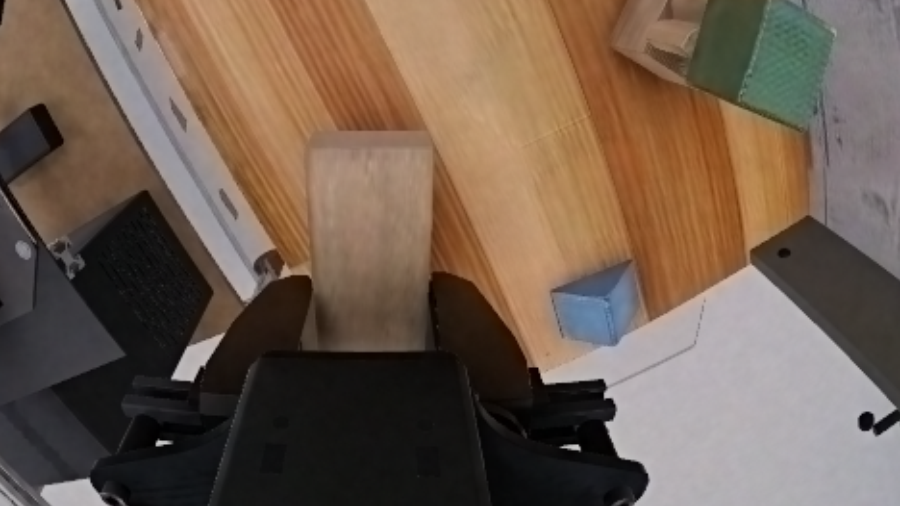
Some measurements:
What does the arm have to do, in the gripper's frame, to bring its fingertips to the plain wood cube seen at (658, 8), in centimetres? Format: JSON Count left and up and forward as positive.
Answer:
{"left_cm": -9.4, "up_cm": 7.9, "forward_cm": 4.9}
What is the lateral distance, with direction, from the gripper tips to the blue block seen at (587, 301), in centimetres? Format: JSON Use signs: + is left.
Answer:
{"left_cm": -8.8}
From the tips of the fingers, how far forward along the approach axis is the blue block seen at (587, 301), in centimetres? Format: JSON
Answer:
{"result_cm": 6.1}
